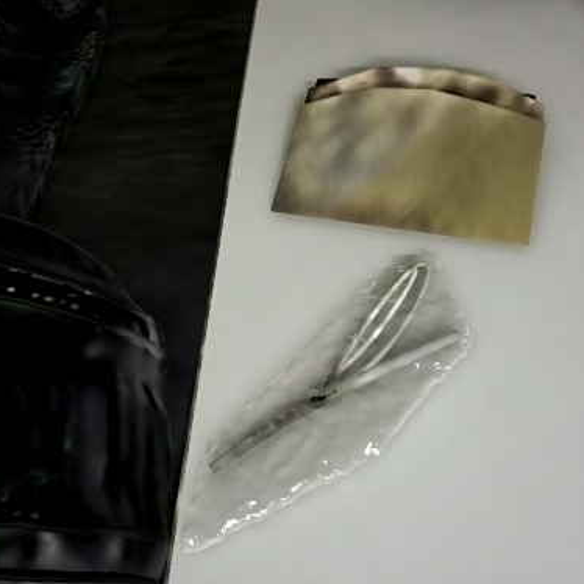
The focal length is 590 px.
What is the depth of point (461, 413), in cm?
30.6
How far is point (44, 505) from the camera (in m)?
0.347
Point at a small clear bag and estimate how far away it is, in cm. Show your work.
Position in the image: (330, 428)
Edge pixels: (203, 549), (449, 284)
Size in pixels = √((449 - 203)² + (549 - 284)²) = 362 px
True size ≈ 19.1 cm
Distance from the camera = focal length × true size / size in pixels = 590 × 19.1 / 362 = 31.1 cm
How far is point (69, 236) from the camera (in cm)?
67.7
